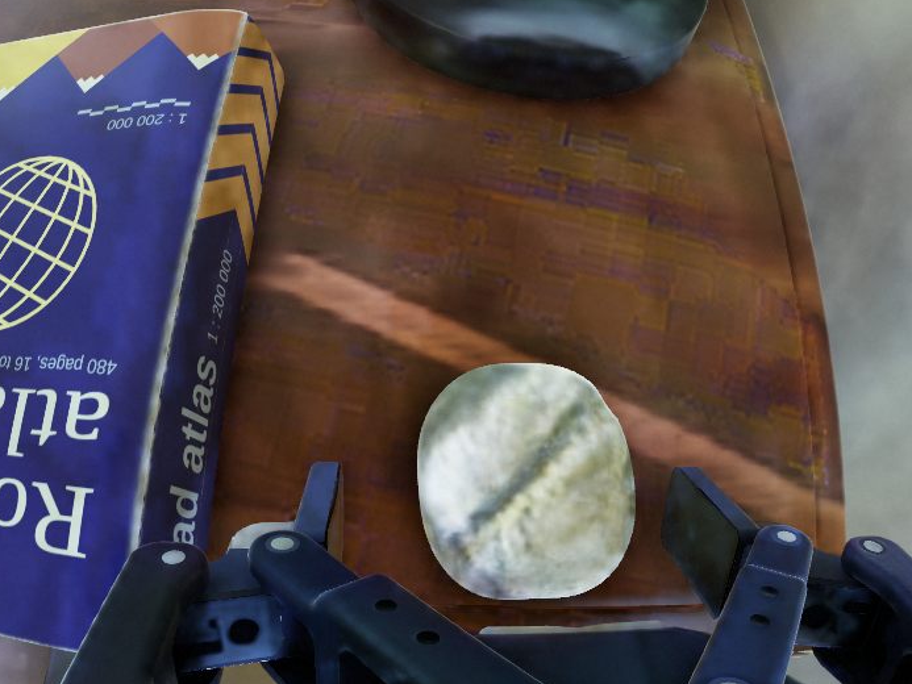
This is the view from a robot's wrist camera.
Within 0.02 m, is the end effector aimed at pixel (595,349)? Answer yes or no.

No

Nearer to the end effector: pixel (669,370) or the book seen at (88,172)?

It's pixel (669,370).

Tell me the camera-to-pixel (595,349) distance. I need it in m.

The camera is 0.194 m from pixel (595,349).

